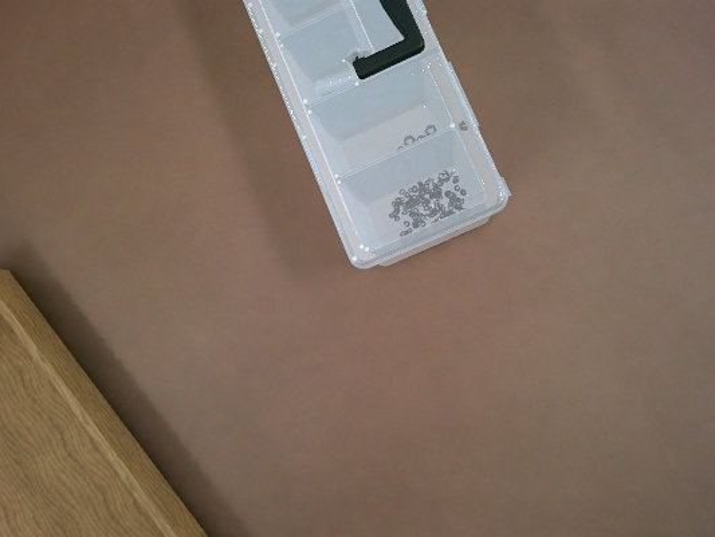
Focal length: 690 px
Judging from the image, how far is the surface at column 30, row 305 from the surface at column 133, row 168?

Estimated: 0.149 meters.

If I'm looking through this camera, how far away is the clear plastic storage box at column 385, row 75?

I'd say 0.457 meters.

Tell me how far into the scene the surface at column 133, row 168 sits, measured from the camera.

Close to 0.610 meters.

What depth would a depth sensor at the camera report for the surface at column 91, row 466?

Close to 0.584 meters.

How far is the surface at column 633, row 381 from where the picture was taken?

Close to 0.518 meters.

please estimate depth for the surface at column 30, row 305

Close to 0.606 meters.

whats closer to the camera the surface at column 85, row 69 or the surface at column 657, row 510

It looks like the surface at column 657, row 510 is nearer.

